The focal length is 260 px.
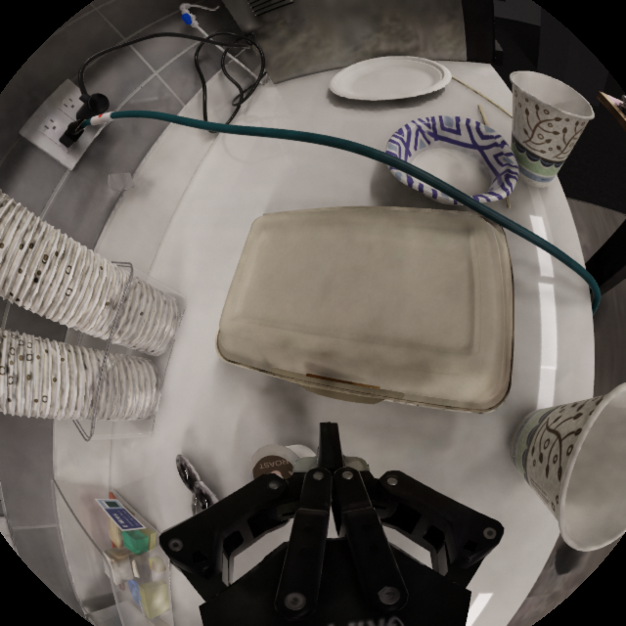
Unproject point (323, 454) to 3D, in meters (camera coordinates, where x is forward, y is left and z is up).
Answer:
(0.113, -0.005, -0.067)

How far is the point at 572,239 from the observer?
17.2 cm

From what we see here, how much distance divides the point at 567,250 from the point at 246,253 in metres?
0.314

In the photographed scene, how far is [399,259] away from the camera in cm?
16.0

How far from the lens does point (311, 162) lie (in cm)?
32.2

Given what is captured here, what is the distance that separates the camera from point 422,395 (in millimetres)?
154

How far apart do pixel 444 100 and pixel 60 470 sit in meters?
0.826

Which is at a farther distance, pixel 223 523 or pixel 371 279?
pixel 371 279

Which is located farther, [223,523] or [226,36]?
[226,36]

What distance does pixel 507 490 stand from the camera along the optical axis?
140 mm

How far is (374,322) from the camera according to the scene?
0.155m

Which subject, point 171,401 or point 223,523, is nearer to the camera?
point 223,523

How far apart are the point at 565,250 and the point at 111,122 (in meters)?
0.628

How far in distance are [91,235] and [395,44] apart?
0.667 metres

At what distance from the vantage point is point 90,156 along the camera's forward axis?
0.241 meters

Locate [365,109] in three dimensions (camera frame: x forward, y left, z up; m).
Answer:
(0.329, -0.084, 0.328)

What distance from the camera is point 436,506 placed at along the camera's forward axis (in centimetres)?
7.4
